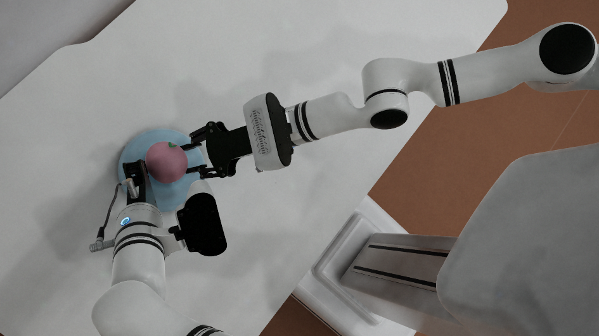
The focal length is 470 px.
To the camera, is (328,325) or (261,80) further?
(328,325)

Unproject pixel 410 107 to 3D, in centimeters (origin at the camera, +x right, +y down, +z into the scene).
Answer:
(24.1, -13.2, 101.9)

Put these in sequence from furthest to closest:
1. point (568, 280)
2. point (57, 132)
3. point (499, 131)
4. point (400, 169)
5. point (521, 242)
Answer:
point (499, 131) → point (400, 169) → point (57, 132) → point (521, 242) → point (568, 280)

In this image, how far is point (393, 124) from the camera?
61.2cm

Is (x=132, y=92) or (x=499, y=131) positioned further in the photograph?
(x=499, y=131)

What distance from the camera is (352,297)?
1.378 meters

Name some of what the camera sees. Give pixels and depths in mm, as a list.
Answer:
- pink peach (168, 169): 715 mm

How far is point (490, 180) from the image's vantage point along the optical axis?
1972 mm

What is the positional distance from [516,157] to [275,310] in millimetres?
1545

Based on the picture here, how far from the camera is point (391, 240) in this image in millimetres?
1278

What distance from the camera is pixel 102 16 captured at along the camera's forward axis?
0.861 metres

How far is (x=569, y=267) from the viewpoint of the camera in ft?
1.567

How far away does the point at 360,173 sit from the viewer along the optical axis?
3.165 ft

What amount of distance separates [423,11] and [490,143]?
1105mm

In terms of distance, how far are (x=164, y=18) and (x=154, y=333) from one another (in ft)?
2.086

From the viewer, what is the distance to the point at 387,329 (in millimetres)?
1443

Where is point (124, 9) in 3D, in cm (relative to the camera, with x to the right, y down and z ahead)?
(-34.3, -31.2, 92.1)

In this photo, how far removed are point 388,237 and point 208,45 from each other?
2.394 feet
